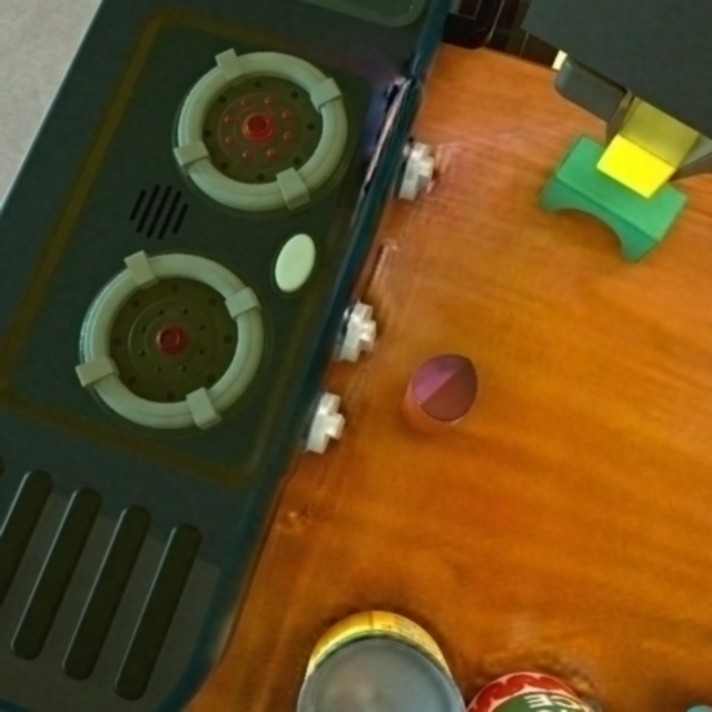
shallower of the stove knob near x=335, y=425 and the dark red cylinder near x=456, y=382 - The dark red cylinder.
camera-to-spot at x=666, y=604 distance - 312 mm.
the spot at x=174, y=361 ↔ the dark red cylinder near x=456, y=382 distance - 128 mm.
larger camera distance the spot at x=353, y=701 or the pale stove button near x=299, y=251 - The pale stove button near x=299, y=251.
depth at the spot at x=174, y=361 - 296 mm.
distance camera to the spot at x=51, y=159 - 321 mm.
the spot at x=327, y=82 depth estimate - 318 mm.
